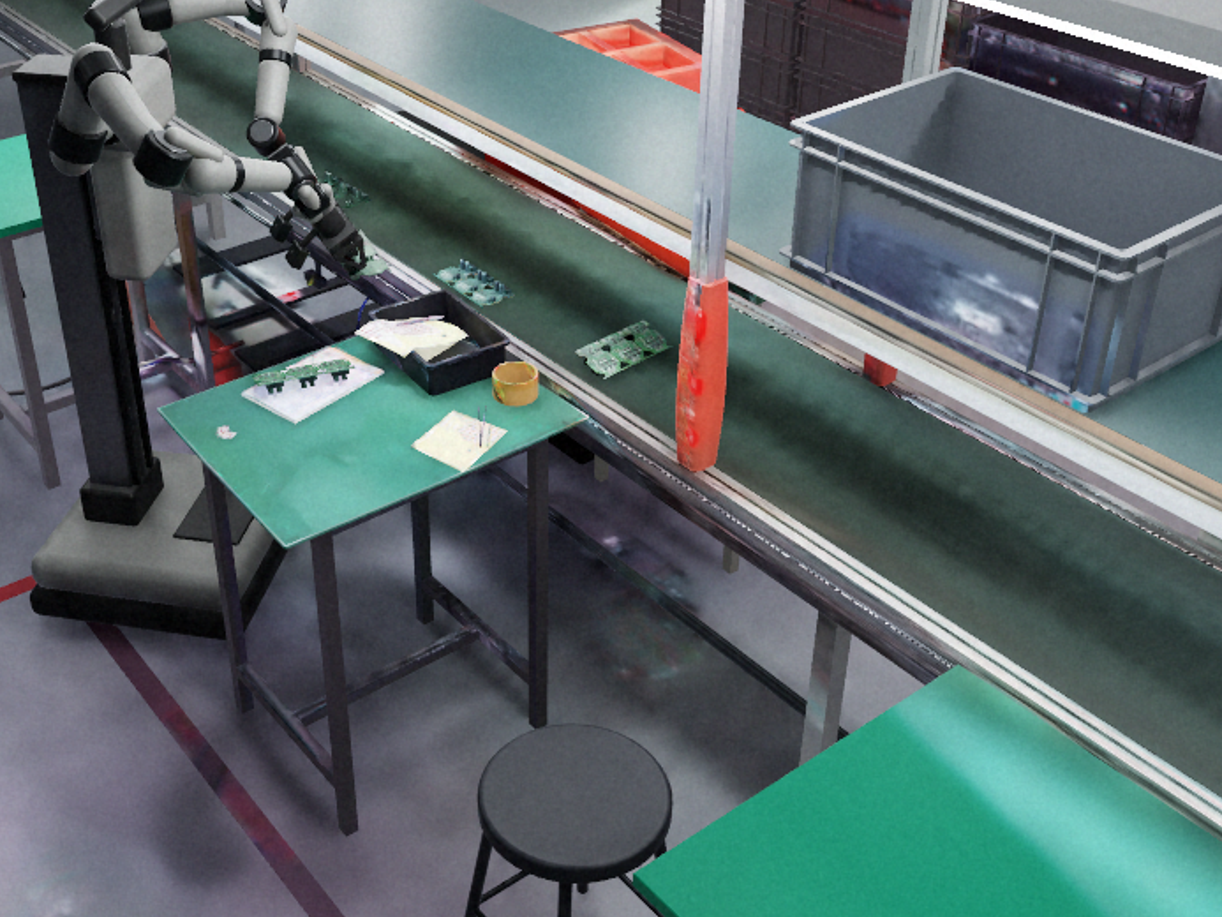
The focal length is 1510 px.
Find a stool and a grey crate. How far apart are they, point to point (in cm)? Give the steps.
Stool: at (586, 797), depth ~ 230.8 cm
Grey crate: at (984, 210), depth ~ 192.6 cm
Offset across the image ~ 98.6 cm
Depth offset = 230.8 - 192.6 = 38.2 cm
Total distance = sqrt(offset across the image**2 + depth offset**2) = sqrt(98.6**2 + 38.2**2) = 105.7 cm
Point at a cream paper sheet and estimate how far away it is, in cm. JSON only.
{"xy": [418, 334], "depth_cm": 284.5}
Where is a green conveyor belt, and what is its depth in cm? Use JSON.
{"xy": [951, 528], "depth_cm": 236.7}
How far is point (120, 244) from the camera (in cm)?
294.0
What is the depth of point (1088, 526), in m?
2.366
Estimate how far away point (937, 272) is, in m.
2.024
